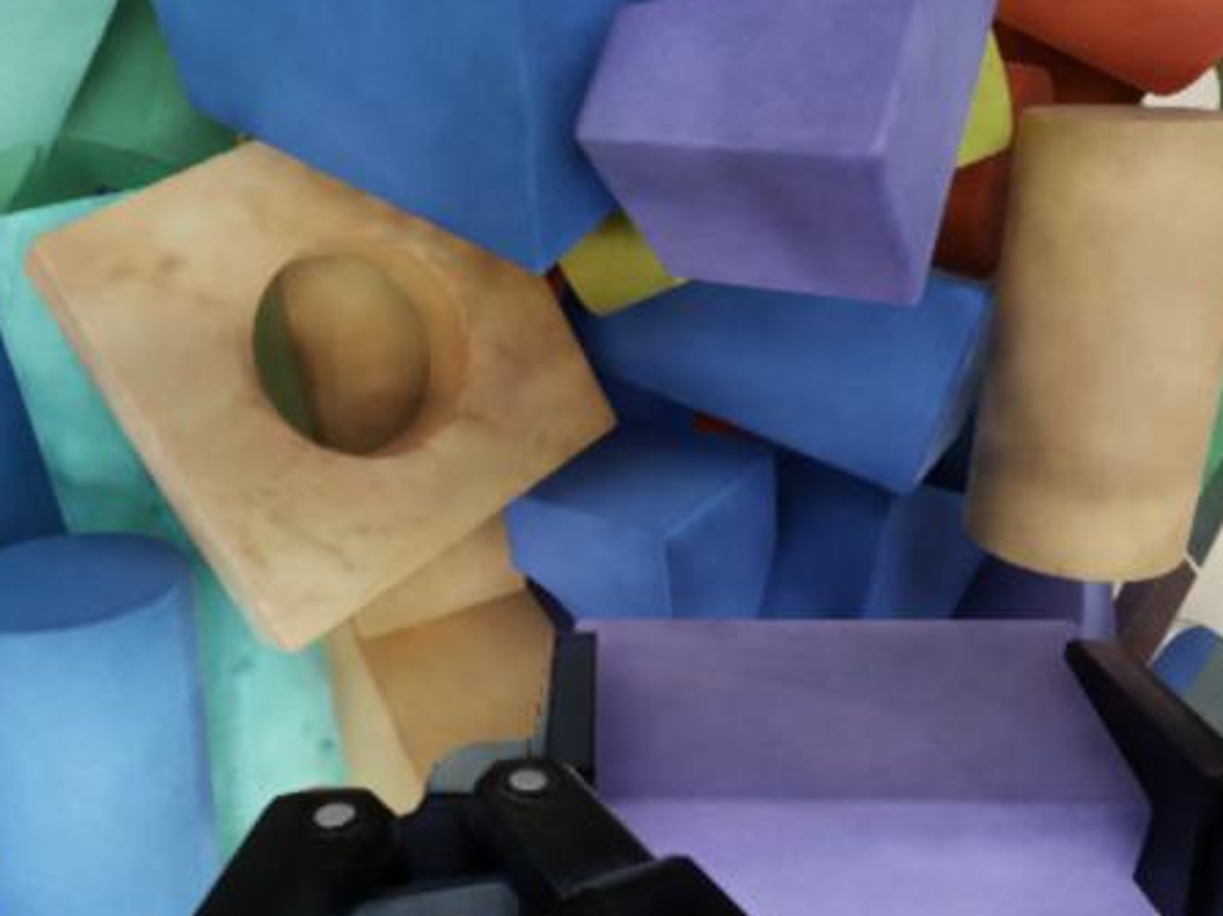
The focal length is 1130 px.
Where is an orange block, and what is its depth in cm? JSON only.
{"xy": [264, 533], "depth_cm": 17.8}
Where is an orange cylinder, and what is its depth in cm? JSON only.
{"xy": [1142, 215], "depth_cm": 17.2}
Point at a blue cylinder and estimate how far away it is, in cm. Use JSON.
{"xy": [61, 766], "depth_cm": 16.7}
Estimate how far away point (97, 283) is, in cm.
16.7
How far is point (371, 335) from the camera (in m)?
0.207
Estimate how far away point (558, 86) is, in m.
0.139
